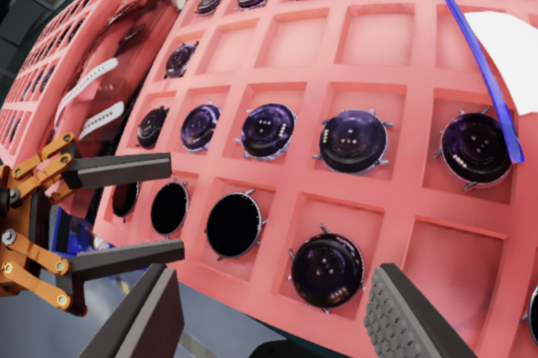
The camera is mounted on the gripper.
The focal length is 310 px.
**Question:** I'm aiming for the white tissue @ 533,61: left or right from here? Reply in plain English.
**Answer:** Should be right.

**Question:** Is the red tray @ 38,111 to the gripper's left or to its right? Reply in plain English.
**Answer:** Left for the red tray @ 38,111.

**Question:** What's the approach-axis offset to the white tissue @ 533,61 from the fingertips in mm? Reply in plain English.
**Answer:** That'd be 60 millimeters.

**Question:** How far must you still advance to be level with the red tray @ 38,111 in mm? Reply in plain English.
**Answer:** I'd say 226 millimeters.

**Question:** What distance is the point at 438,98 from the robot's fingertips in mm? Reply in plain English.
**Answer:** About 156 millimeters.

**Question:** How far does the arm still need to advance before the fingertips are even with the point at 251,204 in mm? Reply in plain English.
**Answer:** 112 millimeters.

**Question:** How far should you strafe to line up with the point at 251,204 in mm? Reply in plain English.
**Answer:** It's 11 millimeters to the left.

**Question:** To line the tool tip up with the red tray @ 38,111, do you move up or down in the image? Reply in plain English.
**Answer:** It has to go up to point at the red tray @ 38,111.

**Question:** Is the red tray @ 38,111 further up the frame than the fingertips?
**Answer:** Yes.

